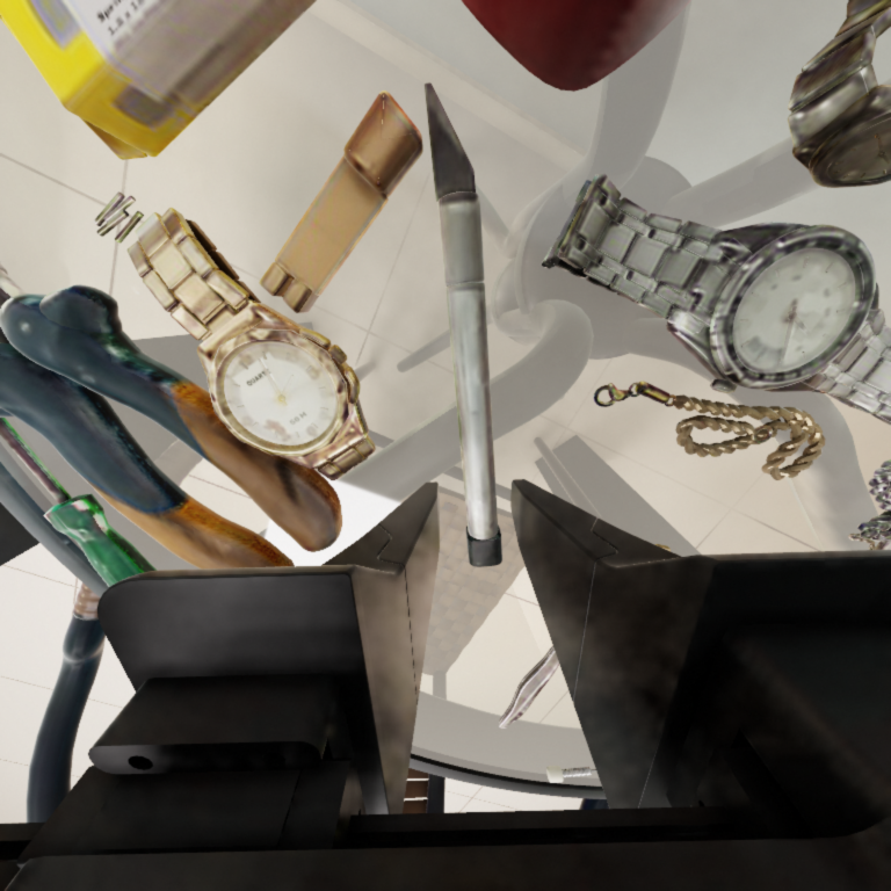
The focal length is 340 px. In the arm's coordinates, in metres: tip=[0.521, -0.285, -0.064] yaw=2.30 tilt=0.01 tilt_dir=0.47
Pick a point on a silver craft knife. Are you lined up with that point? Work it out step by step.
Silver craft knife: at (469, 328)
Where the gripper would land: (470, 471)
Gap right in the image ≈ -0.001 m
Gap up in the image ≈ 0.052 m
Image right, in the arm's axes = (cos(yaw), sin(yaw)) = (cos(2.30), sin(2.30)) = (-0.666, 0.746)
Image up, in the arm's axes = (-sin(yaw), cos(yaw)) = (-0.746, -0.666)
Move = gap right × image right + gap up × image up = -0.001 × (-0.666, 0.746) + 0.052 × (-0.746, -0.666) = (-0.038, -0.035) m
New position = tip + move = (0.521, -0.285) + (-0.038, -0.035) = (0.483, -0.320) m
Distance to move = √((-0.038)² + (-0.035)²) = 0.052 m
Lined up (within 0.02 m)? 0.052 ≥ 0.02, so no
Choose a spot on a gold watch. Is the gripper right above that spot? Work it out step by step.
Gold watch: at (267, 392)
Where the gripper would land: (470, 471)
Gap right in the image ≈ -0.067 m
Gap up in the image ≈ 0.033 m
Image right, in the arm's axes = (cos(yaw), sin(yaw)) = (cos(2.30), sin(2.30)) = (-0.666, 0.746)
Image up, in the arm's axes = (-sin(yaw), cos(yaw)) = (-0.746, -0.666)
Move = gap right × image right + gap up × image up = -0.067 × (-0.666, 0.746) + 0.033 × (-0.746, -0.666) = (0.020, -0.072) m
New position = tip + move = (0.521, -0.285) + (0.020, -0.072) = (0.541, -0.357) m
Distance to move = √(0.020² + (-0.072)²) = 0.075 m
Lined up (within 0.02 m)? 0.075 ≥ 0.02, so no
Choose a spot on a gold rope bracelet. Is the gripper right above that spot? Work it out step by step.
Gold rope bracelet: at (717, 407)
Where the gripper would land: (470, 471)
Gap right in the image ≈ 0.093 m
Gap up in the image ≈ 0.020 m
Image right, in the arm's axes = (cos(yaw), sin(yaw)) = (cos(2.30), sin(2.30)) = (-0.666, 0.746)
Image up, in the arm's axes = (-sin(yaw), cos(yaw)) = (-0.746, -0.666)
Move = gap right × image right + gap up × image up = 0.093 × (-0.666, 0.746) + 0.020 × (-0.746, -0.666) = (-0.077, 0.056) m
New position = tip + move = (0.521, -0.285) + (-0.077, 0.056) = (0.444, -0.229) m
Distance to move = √((-0.077)² + 0.056²) = 0.095 m
Lined up (within 0.02 m)? 0.095 ≥ 0.02, so no
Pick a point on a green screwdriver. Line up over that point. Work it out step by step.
Green screwdriver: at (111, 565)
Where the gripper would land: (470, 471)
Gap right in the image ≈ -0.149 m
Gap up in the image ≈ -0.038 m
Image right, in the arm's axes = (cos(yaw), sin(yaw)) = (cos(2.30), sin(2.30)) = (-0.666, 0.746)
Image up, in the arm's axes = (-sin(yaw), cos(yaw)) = (-0.746, -0.666)
Move = gap right × image right + gap up × image up = -0.149 × (-0.666, 0.746) + (-0.038) × (-0.746, -0.666) = (0.128, -0.086) m
New position = tip + move = (0.521, -0.285) + (0.128, -0.086) = (0.649, -0.371) m
Distance to move = √(0.128² + (-0.086)²) = 0.154 m
Lined up before moving (within 0.02 m)? 0.154 ≥ 0.02, so no
